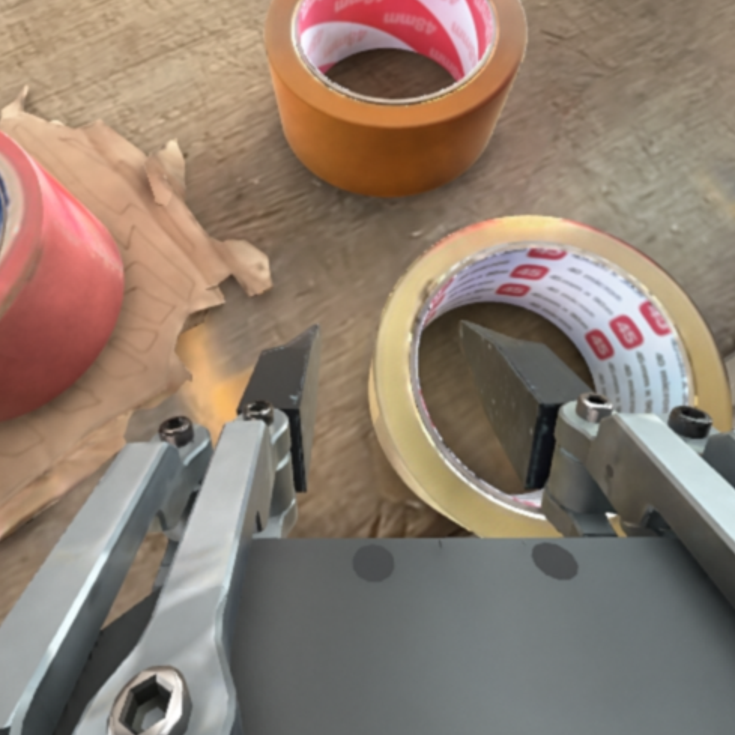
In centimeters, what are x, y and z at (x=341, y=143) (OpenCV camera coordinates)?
(-1.1, -8.8, 15.6)

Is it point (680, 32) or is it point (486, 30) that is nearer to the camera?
point (486, 30)

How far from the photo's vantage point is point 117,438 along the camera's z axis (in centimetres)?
16.1

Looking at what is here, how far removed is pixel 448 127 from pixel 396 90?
0.238 ft

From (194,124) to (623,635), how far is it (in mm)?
235

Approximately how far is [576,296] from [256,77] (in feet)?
0.607

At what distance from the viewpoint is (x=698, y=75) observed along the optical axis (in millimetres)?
206

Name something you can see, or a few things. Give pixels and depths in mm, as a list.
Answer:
- orange-brown tape roll [487, 53]: 153 mm
- red tape roll [51, 244]: 124 mm
- pale yellow tape roll [647, 307]: 132 mm

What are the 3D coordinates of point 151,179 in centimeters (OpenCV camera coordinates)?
(-9.8, -8.5, 17.6)

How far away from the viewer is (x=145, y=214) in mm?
177

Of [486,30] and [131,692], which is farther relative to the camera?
[486,30]

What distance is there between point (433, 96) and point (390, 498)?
0.149 m

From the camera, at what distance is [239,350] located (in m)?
0.170

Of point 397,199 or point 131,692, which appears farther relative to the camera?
point 397,199

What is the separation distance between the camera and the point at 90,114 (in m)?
0.191

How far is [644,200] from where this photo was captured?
190 mm

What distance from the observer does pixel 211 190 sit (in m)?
0.185

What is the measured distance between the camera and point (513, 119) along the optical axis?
19.7 cm
